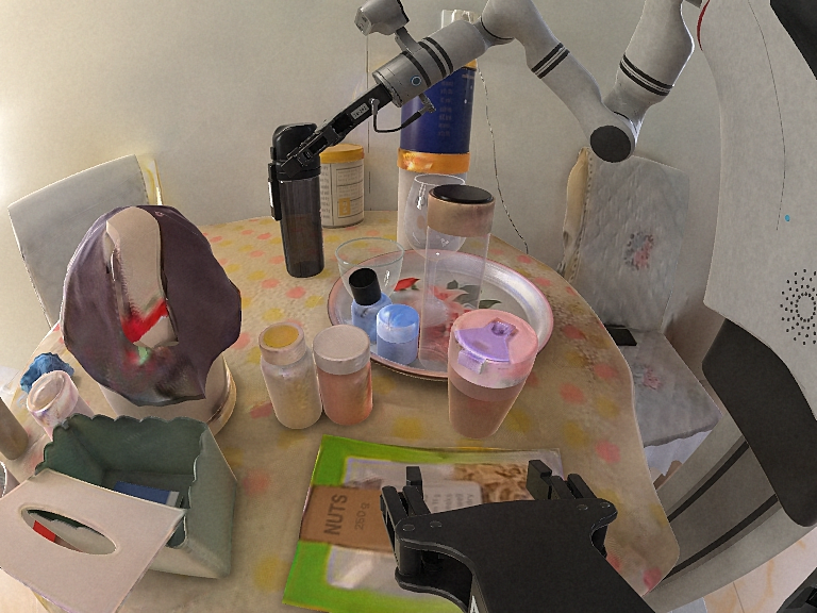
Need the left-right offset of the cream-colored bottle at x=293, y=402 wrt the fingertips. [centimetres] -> Maybe 14.0 cm to the left.
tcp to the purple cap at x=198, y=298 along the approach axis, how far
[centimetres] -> Around 8.5 cm forward.
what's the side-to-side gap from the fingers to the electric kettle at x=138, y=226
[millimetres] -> Close to 244 mm to the left.
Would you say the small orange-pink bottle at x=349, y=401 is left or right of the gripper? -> Going by the photo, left.
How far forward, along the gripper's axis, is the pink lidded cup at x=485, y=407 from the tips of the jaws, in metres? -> 0.112 m forward.
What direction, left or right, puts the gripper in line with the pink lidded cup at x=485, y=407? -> Hmm, right.
